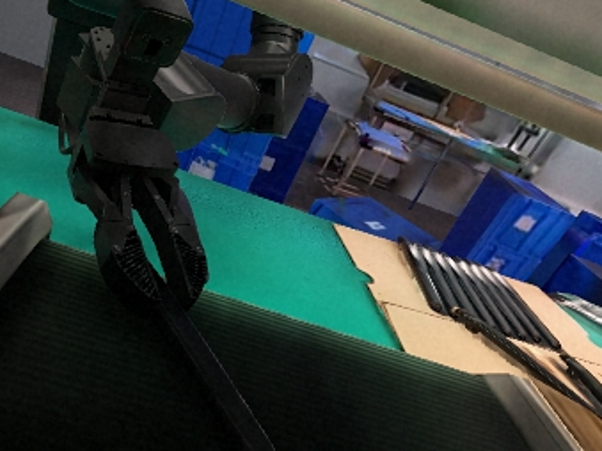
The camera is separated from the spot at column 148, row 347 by 13.0 inches.
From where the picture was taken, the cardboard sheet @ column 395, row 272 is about 35.2 inches away.
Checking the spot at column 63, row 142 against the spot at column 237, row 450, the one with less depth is the spot at column 237, row 450.
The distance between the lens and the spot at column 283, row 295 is 26.1 inches.
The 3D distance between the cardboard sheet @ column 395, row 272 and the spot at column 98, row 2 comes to 25.1 inches.
